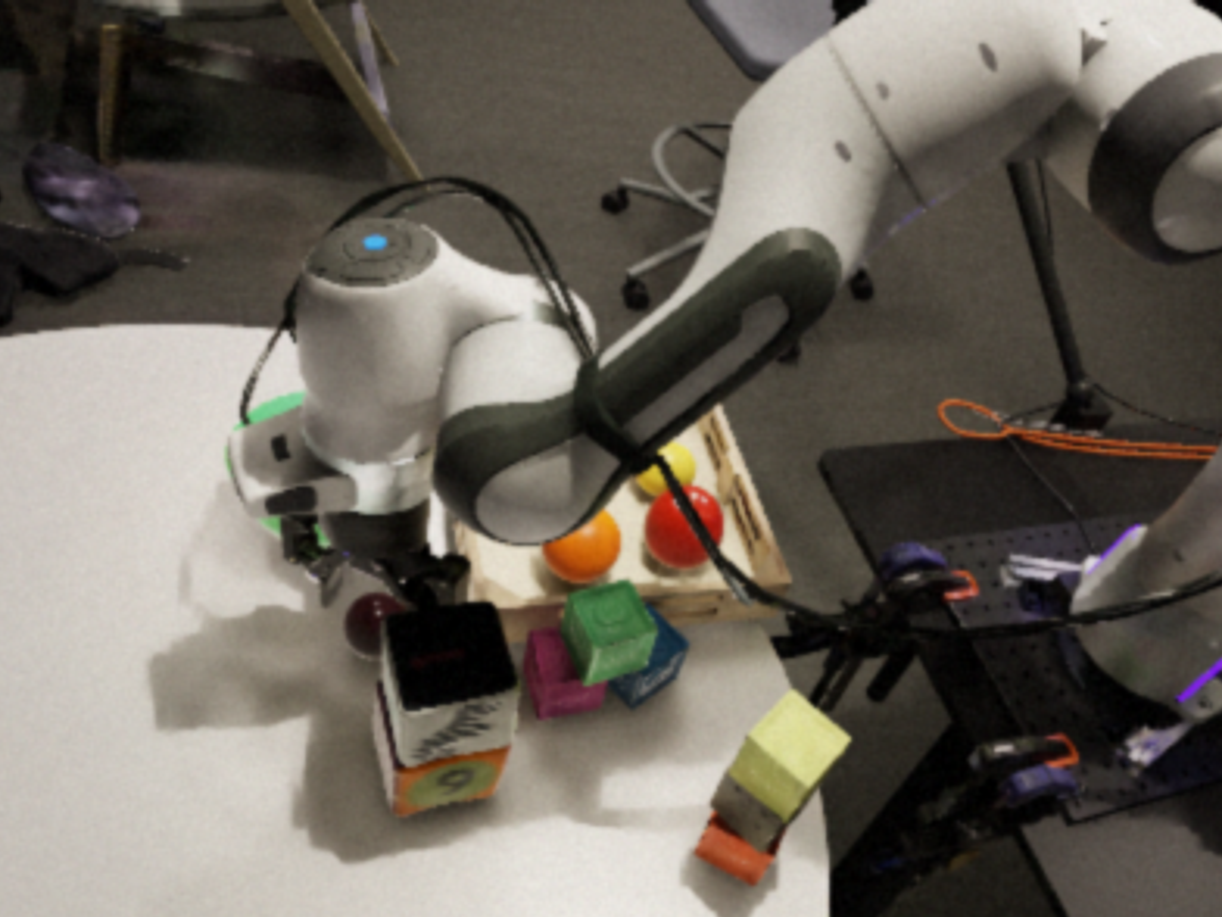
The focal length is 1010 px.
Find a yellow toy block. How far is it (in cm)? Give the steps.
Pixel: (780, 756)
Endpoints: (753, 795), (822, 714)
Span in the image = sqrt((822 - 753)^2 + (795 - 714)^2) = 106 px
Physical span ≈ 7.4 cm
Distance = focal length * physical span / span in the image = 1010 * 7.4 / 106 = 70.5 cm
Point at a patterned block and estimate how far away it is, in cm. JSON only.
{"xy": [431, 784], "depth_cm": 71.5}
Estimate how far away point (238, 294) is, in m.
2.15
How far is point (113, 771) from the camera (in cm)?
71.3
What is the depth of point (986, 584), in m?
1.01
